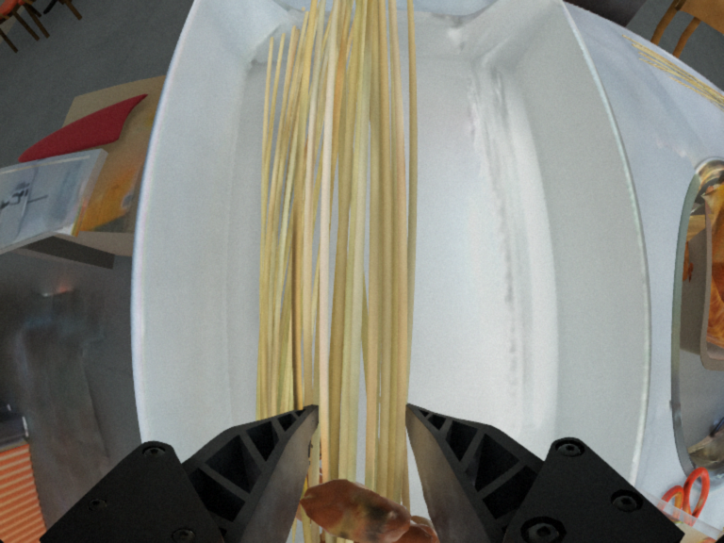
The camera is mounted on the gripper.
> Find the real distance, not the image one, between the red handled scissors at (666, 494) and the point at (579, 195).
about 295mm
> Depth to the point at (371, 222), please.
about 101mm
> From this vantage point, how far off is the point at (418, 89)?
about 210mm
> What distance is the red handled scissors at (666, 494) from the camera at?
about 164mm
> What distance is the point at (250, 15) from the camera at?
about 175mm
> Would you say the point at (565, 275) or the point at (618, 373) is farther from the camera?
the point at (565, 275)
